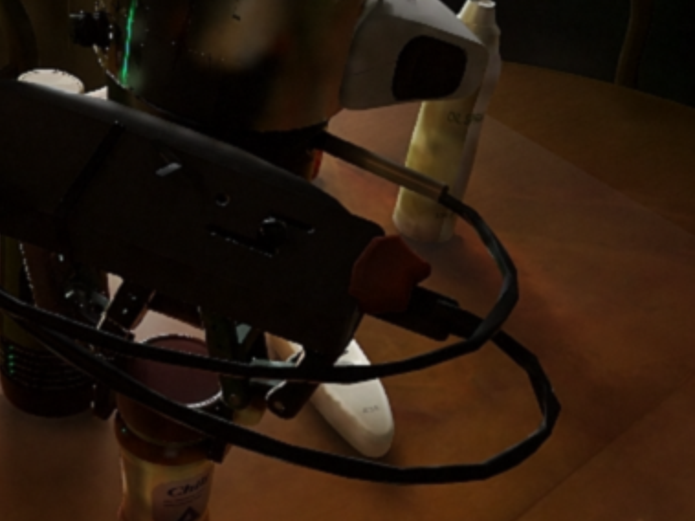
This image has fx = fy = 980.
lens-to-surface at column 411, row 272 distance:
27 cm
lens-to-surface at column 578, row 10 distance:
169 cm
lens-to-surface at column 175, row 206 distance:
27 cm
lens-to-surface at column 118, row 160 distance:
27 cm
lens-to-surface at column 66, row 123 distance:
28 cm
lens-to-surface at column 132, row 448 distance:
42 cm
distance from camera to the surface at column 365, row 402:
63 cm
